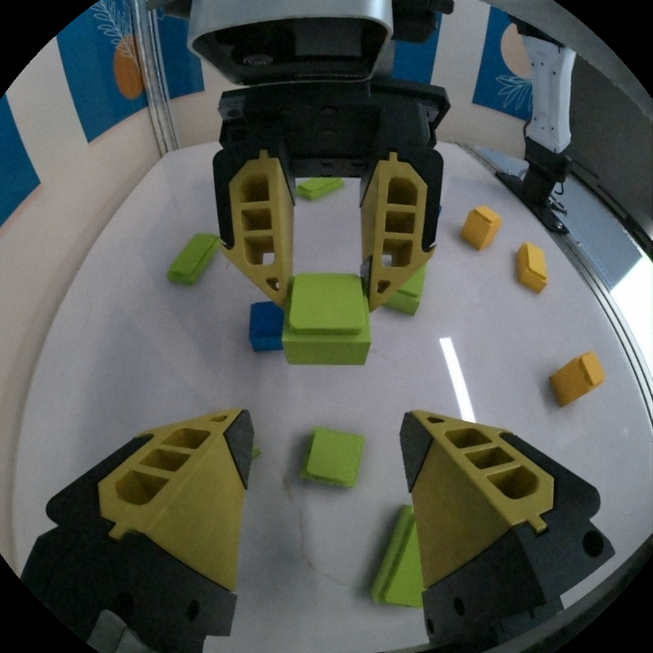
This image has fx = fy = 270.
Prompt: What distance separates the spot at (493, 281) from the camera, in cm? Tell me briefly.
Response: I'd say 25.5cm.

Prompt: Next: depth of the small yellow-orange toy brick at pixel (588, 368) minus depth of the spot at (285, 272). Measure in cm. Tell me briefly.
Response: Around 4.5cm deeper.

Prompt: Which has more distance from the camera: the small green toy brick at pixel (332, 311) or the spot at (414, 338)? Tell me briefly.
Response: The spot at (414, 338) is the farther one.

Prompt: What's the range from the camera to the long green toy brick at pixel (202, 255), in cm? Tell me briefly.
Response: The long green toy brick at pixel (202, 255) sits about 24.7cm away.

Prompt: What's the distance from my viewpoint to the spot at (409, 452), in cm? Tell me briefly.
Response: The depth is 8.4cm.

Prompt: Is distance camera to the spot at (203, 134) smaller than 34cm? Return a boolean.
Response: False

